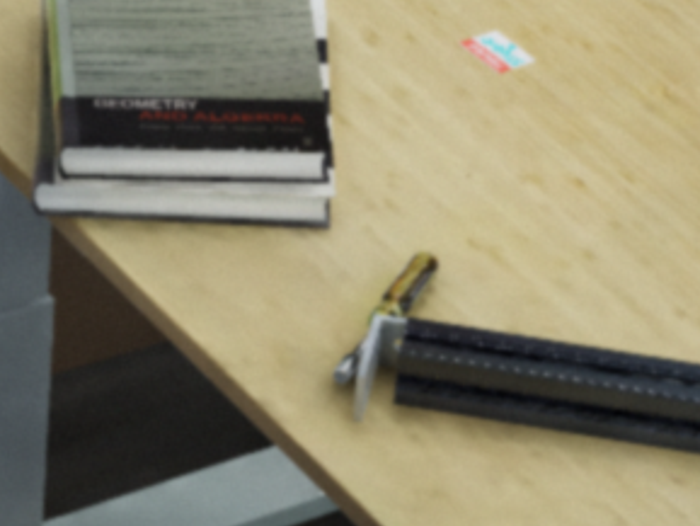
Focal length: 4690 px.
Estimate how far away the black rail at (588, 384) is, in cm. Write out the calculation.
Real span ≈ 6.2 cm
Edges: (583, 436), (593, 346)
Span in the image = √((593 − 583)² + (436 − 346)²) = 91 px
Depth = focal length × real span / span in the image = 4690 × 6.2 / 91 = 319.5 cm
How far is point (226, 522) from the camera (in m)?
4.256
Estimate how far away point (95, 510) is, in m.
4.259
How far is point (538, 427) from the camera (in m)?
3.214
